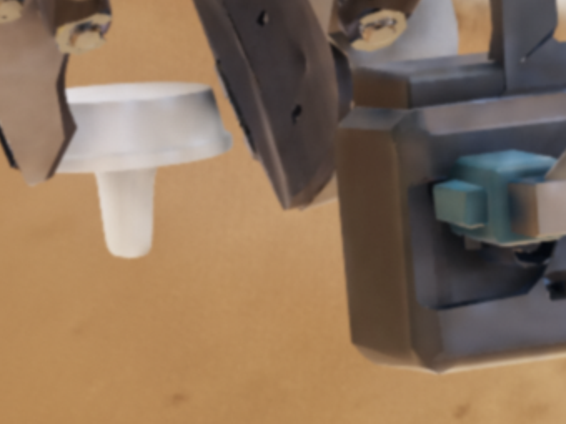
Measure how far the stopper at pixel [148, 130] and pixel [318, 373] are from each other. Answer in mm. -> 176
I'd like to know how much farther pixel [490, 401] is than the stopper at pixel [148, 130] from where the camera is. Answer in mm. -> 165
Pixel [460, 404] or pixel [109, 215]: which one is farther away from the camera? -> pixel [460, 404]
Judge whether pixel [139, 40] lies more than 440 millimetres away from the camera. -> Yes.
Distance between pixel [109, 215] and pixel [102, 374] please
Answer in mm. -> 166
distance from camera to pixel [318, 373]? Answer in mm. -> 1020
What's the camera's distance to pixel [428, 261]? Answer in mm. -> 721
